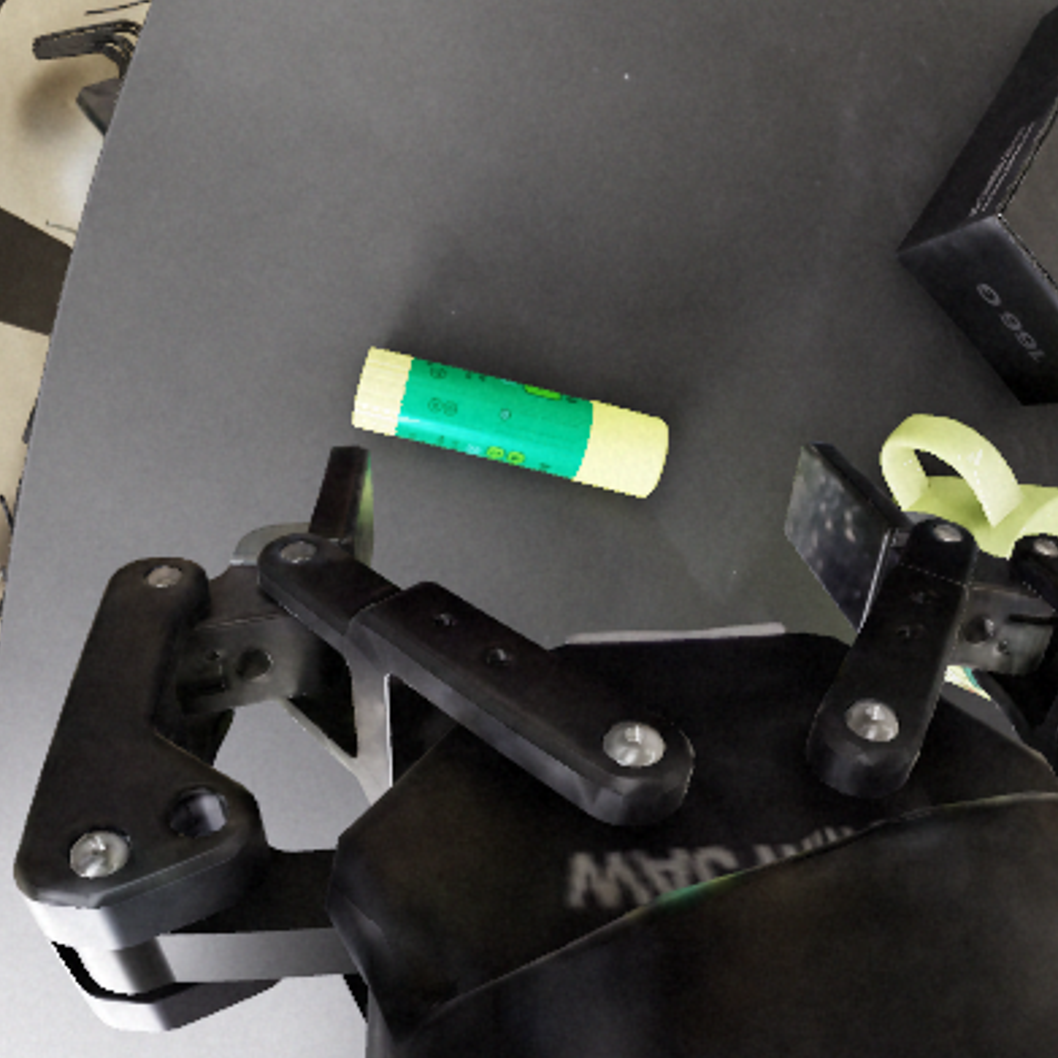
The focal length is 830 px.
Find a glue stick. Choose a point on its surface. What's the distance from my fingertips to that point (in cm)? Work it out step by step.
Where the fingertips would meet: at (580, 460), depth ≈ 17.0 cm
Glue stick: at (537, 423), depth ≈ 29.0 cm
Ahead = object depth − fingertip depth = 29.0 − 17.0 = 12.0 cm
Right of the fingertips ≈ 1.0 cm
Down from the fingertips ≈ -1.7 cm
Distance = √(ahead² + right² + down²) = √(12.0² + 1.0² + (-1.7)²) = 12.2 cm
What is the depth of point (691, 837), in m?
0.068
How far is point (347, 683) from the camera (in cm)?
12.2
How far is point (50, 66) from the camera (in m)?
1.039
